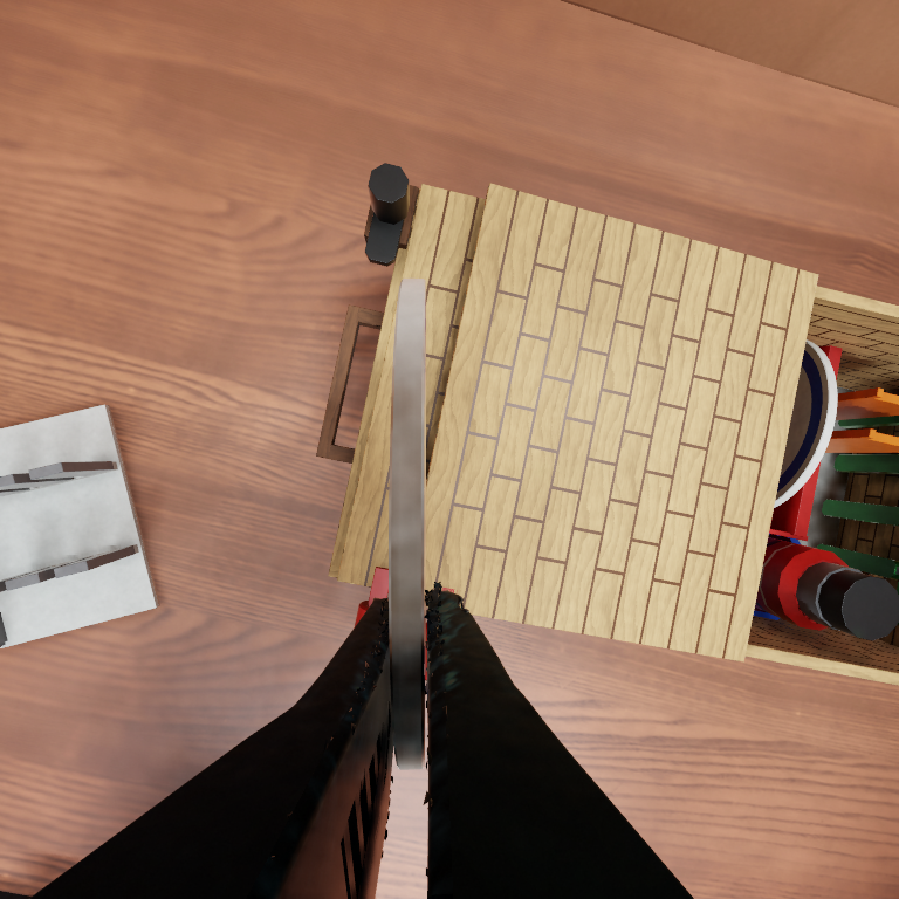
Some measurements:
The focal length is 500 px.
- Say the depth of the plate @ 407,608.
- Depth: 7.1 centimetres.
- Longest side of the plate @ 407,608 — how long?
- Approximately 8.6 centimetres.
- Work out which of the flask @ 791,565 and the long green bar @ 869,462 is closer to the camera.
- The flask is the nearer one.
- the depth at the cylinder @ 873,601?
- Close to 25.4 centimetres.
